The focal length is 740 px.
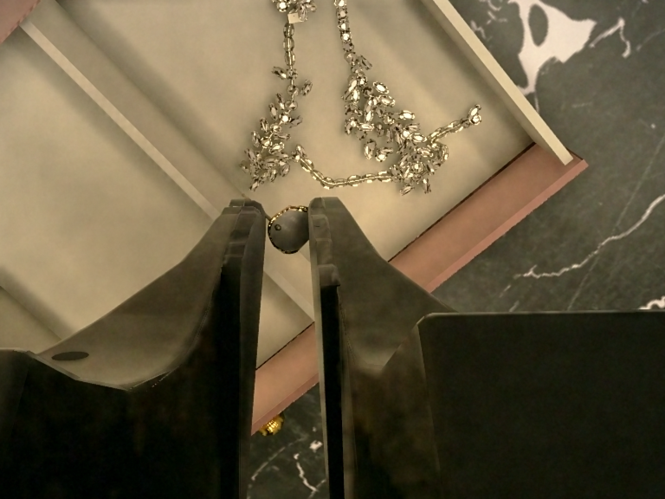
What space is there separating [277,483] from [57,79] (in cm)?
14.5

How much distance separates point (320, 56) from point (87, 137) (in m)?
0.067

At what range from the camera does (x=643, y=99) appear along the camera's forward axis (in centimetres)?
20.6

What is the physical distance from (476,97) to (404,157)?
25 millimetres

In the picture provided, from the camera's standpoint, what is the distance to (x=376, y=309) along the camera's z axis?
0.090 meters

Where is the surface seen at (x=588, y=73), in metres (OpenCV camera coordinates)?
(0.070, -0.048, 0.203)

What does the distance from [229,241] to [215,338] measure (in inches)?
0.81

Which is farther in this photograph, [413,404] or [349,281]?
[349,281]

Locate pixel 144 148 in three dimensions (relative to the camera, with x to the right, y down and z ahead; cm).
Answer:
(-4.4, -2.4, 17.4)

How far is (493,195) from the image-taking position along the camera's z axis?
19.7 centimetres

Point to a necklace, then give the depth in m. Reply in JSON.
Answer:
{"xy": [255, 174], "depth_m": 0.202}

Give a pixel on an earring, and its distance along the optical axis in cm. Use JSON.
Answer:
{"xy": [291, 240], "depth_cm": 14.5}

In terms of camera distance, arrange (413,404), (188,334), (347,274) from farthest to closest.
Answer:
(347,274)
(188,334)
(413,404)

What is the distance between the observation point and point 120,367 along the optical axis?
0.224 ft

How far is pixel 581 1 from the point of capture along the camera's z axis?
0.644 feet

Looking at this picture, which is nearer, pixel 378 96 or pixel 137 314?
pixel 137 314

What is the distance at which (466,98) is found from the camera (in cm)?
19.8

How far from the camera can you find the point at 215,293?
0.102m

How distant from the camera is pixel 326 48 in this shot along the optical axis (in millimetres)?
193
